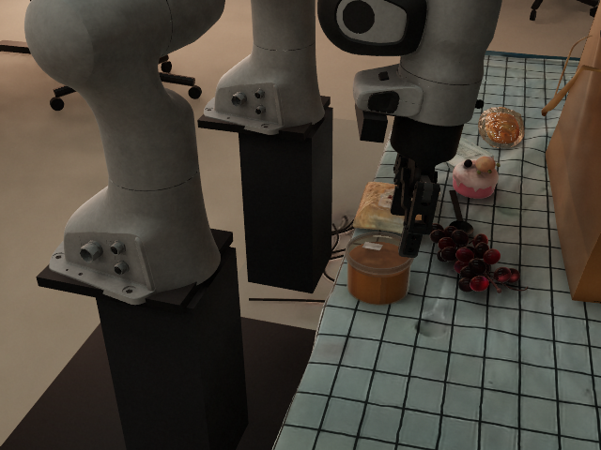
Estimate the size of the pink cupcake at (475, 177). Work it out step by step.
True size ≈ 6.8 cm
Opposite edges: (452, 177), (498, 177)
Size in pixels = 498 - 452 = 46 px
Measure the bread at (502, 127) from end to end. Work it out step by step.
True size ≈ 7.6 cm
Opposite edges: (478, 127), (524, 127)
Size in pixels = 524 - 478 = 46 px
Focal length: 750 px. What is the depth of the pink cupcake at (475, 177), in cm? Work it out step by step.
Depth = focal length * true size / size in pixels = 750 * 6.8 / 46 = 110.9 cm
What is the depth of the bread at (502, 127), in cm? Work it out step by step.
Depth = focal length * true size / size in pixels = 750 * 7.6 / 46 = 123.9 cm
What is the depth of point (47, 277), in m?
0.96
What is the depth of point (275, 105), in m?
1.32
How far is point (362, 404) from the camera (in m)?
0.79
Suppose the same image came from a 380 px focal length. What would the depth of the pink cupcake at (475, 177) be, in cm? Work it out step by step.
Depth = focal length * true size / size in pixels = 380 * 6.8 / 46 = 56.2 cm
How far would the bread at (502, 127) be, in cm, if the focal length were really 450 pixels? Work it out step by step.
Depth = focal length * true size / size in pixels = 450 * 7.6 / 46 = 74.3 cm
